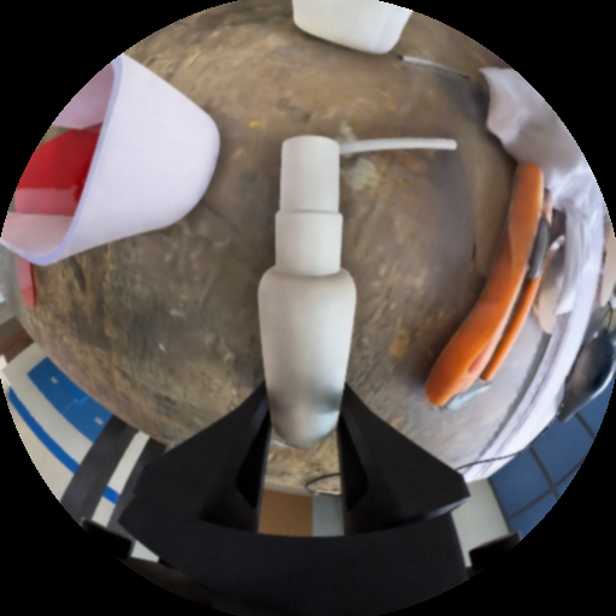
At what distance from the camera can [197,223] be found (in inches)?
3.08

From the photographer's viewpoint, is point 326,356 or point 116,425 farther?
point 116,425

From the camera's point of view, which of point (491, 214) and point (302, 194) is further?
point (491, 214)

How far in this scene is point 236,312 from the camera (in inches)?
3.73

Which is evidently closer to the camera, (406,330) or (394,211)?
(394,211)

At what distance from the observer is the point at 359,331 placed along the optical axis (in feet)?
0.321

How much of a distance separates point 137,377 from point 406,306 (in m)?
0.176

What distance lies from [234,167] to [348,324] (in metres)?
0.073

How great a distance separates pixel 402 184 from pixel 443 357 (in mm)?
82

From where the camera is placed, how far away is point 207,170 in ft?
0.209

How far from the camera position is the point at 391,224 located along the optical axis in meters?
0.078

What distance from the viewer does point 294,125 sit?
6.3cm

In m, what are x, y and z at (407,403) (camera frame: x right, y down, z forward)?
(0.063, 0.061, 0.119)

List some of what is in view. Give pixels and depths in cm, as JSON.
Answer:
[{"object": "white bottle", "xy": [317, 312], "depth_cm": 5.8}, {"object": "orange utility knife", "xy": [498, 300], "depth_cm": 7.3}, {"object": "white sheets", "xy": [526, 398], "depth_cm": 12.0}]

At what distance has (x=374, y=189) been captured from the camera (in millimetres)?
73

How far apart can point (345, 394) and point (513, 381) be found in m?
0.166

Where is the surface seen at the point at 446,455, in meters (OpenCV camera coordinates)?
(0.148, 0.157, 0.161)

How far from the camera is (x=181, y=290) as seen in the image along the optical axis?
0.297 feet
